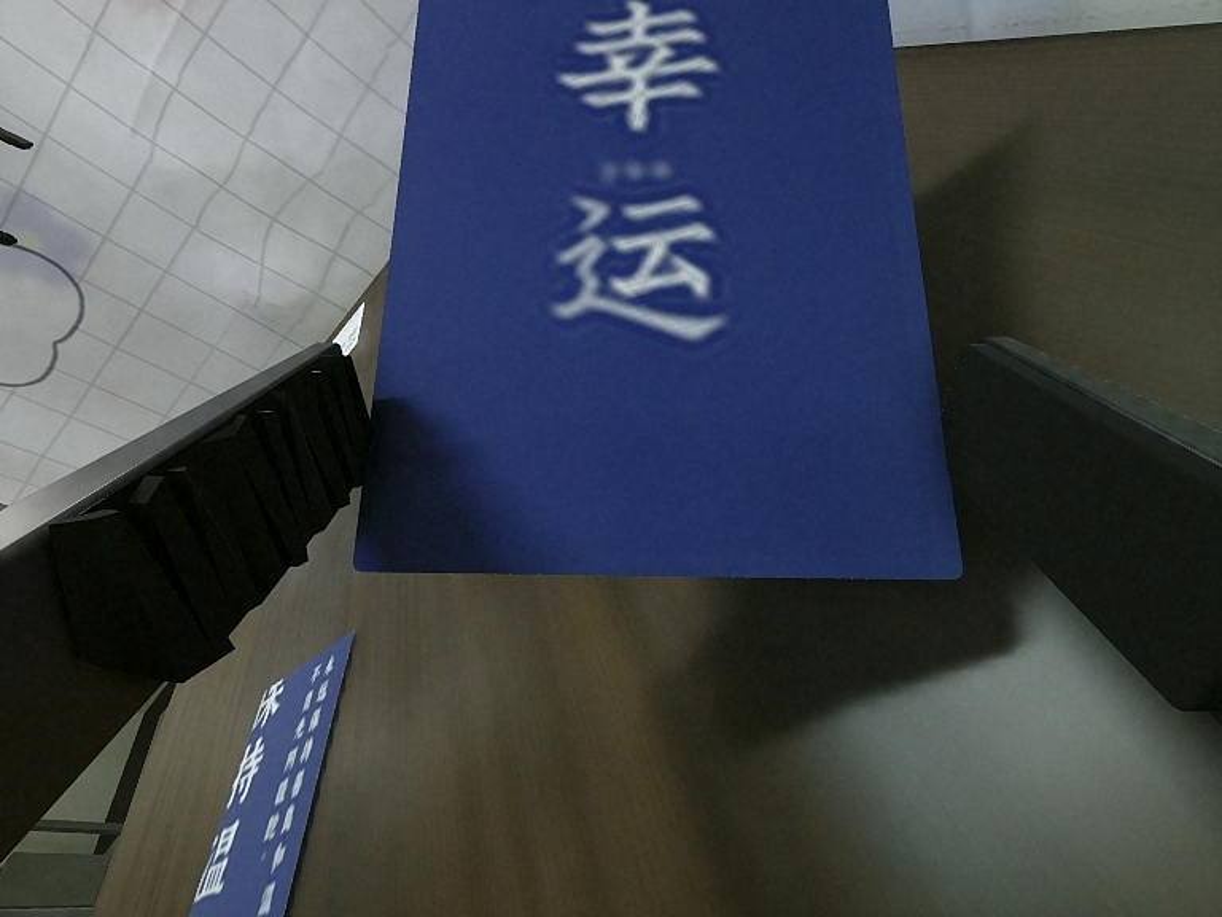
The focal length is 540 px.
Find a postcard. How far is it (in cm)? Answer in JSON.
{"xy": [727, 257], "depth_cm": 9.3}
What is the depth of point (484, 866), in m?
0.140
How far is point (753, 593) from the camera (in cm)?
12.6
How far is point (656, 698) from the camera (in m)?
0.130
